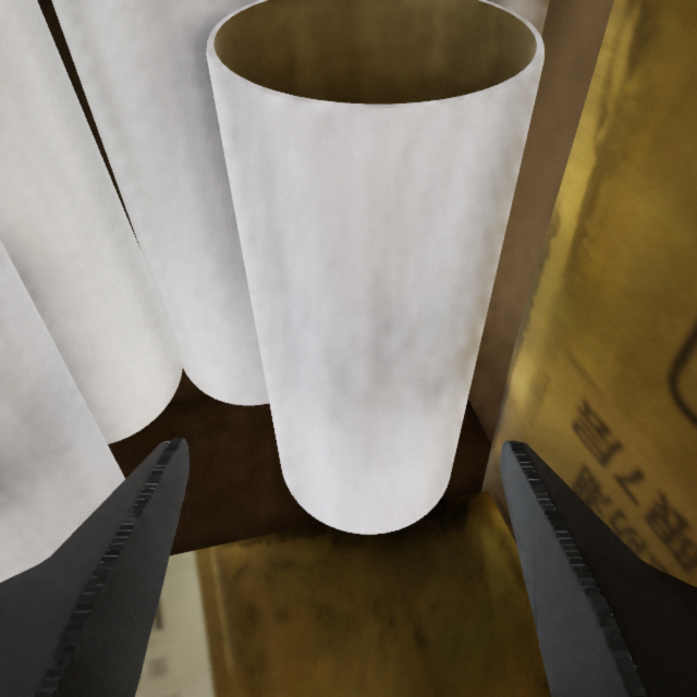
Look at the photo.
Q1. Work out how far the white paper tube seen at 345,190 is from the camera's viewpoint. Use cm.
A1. around 6.8 centimetres

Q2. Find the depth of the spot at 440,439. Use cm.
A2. around 11.3 centimetres

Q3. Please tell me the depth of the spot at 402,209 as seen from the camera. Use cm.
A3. around 6.9 centimetres

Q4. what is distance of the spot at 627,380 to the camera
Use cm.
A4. around 9.3 centimetres

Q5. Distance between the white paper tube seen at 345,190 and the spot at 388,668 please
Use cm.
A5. around 11.7 centimetres

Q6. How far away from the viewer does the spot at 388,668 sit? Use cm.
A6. around 13.6 centimetres

